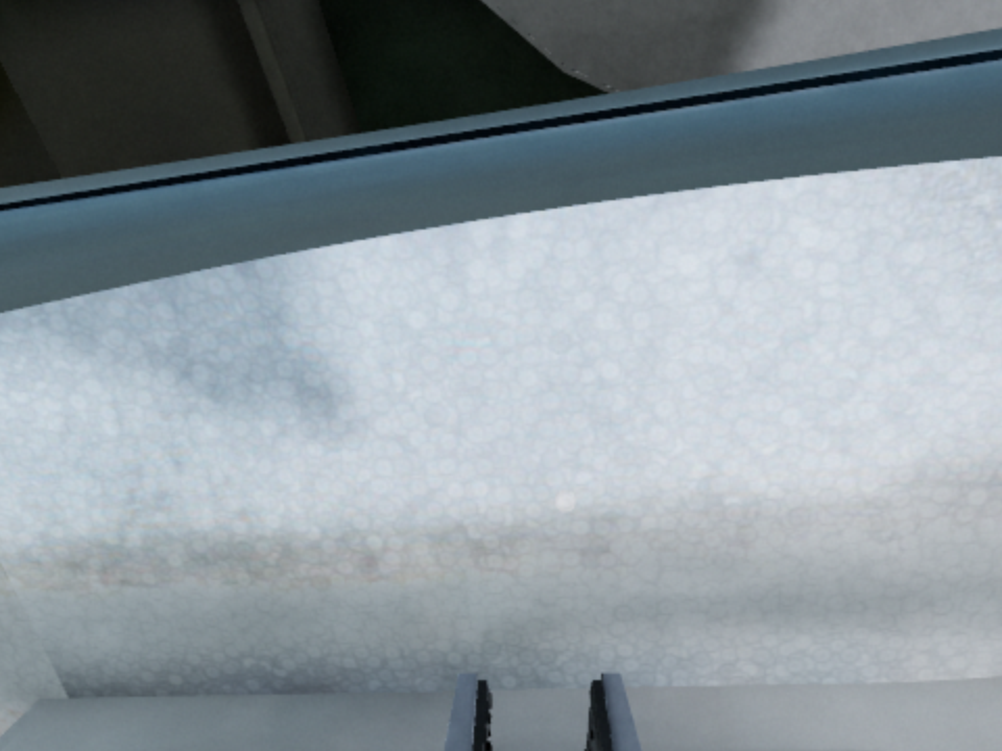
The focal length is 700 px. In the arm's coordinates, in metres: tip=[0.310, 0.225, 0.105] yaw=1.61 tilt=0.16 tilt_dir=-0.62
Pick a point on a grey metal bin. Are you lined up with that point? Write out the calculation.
Grey metal bin: at (850, 76)
Going straight down, the gripper lands at: (562, 464)
Offset right in the picture ≈ 0.080 m
Offset up in the picture ≈ 0.115 m
Picture right, in the arm's axes = (cos(yaw), sin(yaw)) = (cos(1.61), sin(1.61)) = (-0.039, 0.999)
Picture up, in the arm's axes = (-sin(yaw), cos(yaw)) = (-0.999, -0.039)
Move = offset right × picture right + offset up × picture up = 0.080 × (-0.039, 0.999) + 0.115 × (-0.999, -0.039) = (-0.118, 0.075) m
Goal = tip + move = (0.310, 0.225) + (-0.118, 0.075) = (0.192, 0.300) m
Distance to move = √((-0.118)² + 0.075²) = 0.140 m
Lined up (within 0.02 m)? 0.140 ≥ 0.02, so no
